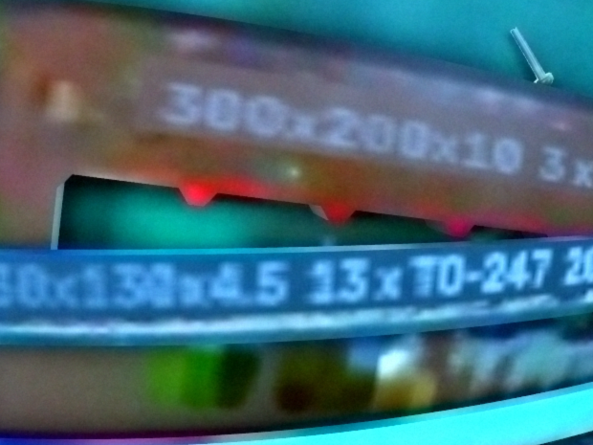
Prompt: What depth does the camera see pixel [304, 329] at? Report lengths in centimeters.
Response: Somewhere near 10.5 cm.

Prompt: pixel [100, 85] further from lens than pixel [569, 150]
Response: nope

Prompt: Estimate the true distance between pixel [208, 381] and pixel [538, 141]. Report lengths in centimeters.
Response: About 7.8 cm, straight-line.

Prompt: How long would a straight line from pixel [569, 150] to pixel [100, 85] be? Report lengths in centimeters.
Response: I get 9.2 cm.

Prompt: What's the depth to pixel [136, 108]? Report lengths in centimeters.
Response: Close to 9.7 cm.

